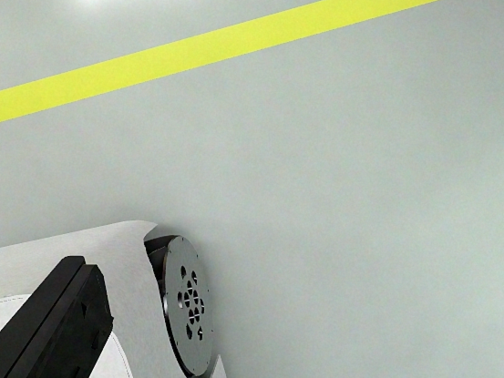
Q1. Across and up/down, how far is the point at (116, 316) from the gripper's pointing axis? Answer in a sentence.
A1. It's 0.194 m to the left and 0.273 m down in the gripper's frame.

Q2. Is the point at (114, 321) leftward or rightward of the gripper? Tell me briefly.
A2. Hmm, left.

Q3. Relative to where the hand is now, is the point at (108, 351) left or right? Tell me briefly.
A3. Pretty sure it's left.

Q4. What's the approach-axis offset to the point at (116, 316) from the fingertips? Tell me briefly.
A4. About 0.283 m along the axis.

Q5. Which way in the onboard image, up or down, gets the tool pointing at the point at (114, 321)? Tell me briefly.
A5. Down, in the image.

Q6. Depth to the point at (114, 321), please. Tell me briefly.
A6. It's 0.455 m away.

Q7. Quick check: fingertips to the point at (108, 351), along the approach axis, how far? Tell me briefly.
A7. 0.256 m more.

